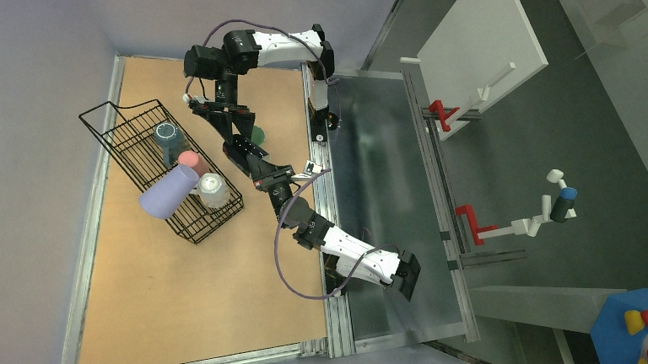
(1) Of the black dish rack near column 164, row 172 and the black cup near column 241, row 163, which lies nearer to the camera?
[1] the black cup [2] the black dish rack
Solution: [1] the black cup
(2) the spot at pixel column 376, row 137 further from lens than the purple cup near column 159, row 195
[1] Yes [2] No
Solution: [1] Yes
(3) The spot at pixel column 115, row 207 is it farther from camera than the spot at pixel column 165, row 184?
[1] No [2] Yes
Solution: [2] Yes
(4) I want the one farther from the camera, the spot at pixel column 375, row 48 or the spot at pixel column 387, row 259.
[1] the spot at pixel column 387, row 259 [2] the spot at pixel column 375, row 48
Solution: [2] the spot at pixel column 375, row 48
(5) Depth of the spot at pixel column 45, row 152 from the viewer?
[1] 199.2 centimeters [2] 119.0 centimeters [3] 333.4 centimeters [4] 71.1 centimeters
Solution: [4] 71.1 centimeters
(6) Next, the distance between the black cup near column 241, row 163 and the purple cup near column 159, row 195.
[1] 9.8 centimeters [2] 44.1 centimeters [3] 20.8 centimeters
Solution: [3] 20.8 centimeters
(7) Compute the depth of the spot at pixel column 568, row 199 in camera coordinates.
[1] 48.0 centimeters [2] 77.6 centimeters [3] 18.4 centimeters [4] 29.7 centimeters
Solution: [2] 77.6 centimeters
(8) Measure the straight-line distance from the spot at pixel column 568, row 199 to the black dish rack near column 164, row 172.
[1] 25.7 centimeters [2] 118.8 centimeters [3] 55.3 centimeters
Solution: [2] 118.8 centimeters
